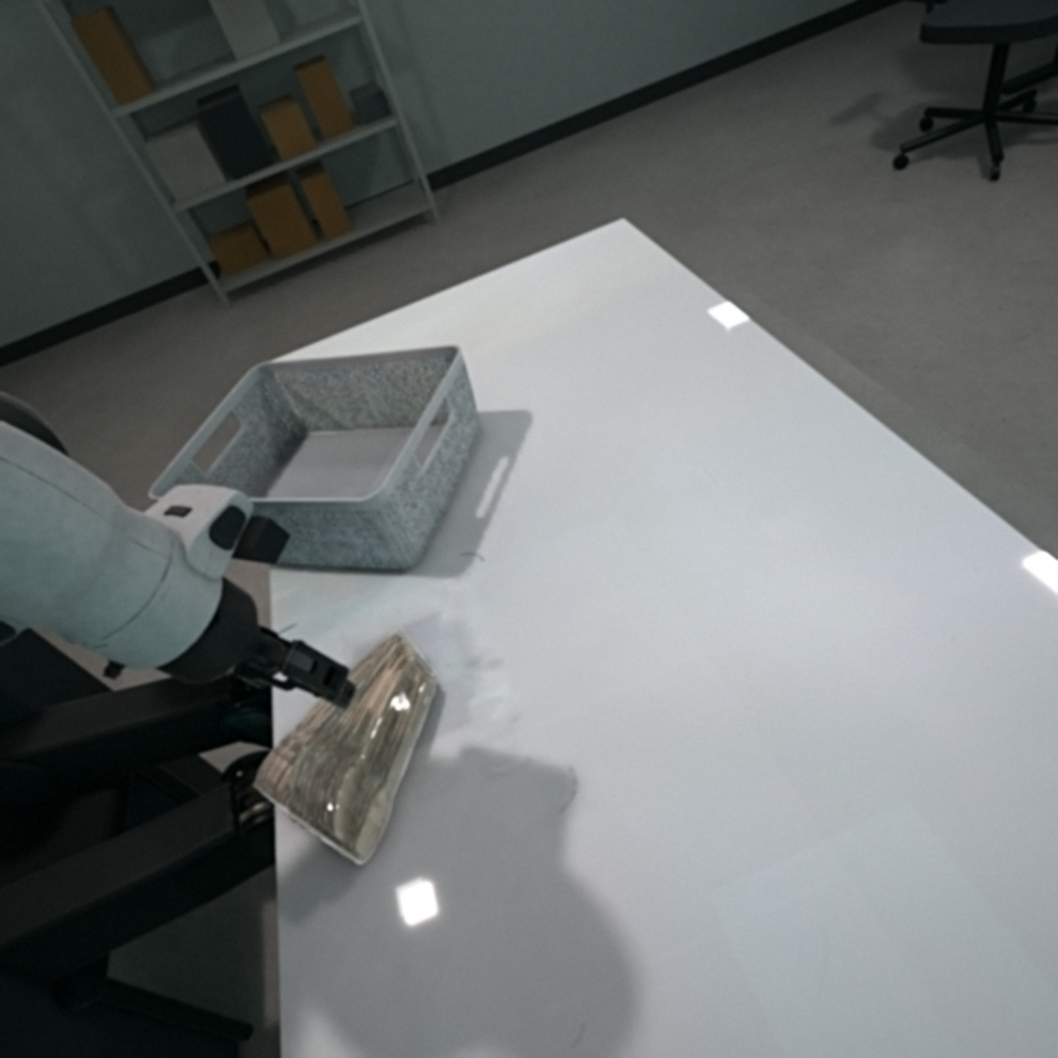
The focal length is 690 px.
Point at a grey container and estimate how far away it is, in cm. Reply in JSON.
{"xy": [323, 502], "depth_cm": 76.5}
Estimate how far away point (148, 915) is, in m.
0.92
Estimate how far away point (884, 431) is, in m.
0.79
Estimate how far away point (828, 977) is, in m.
0.47
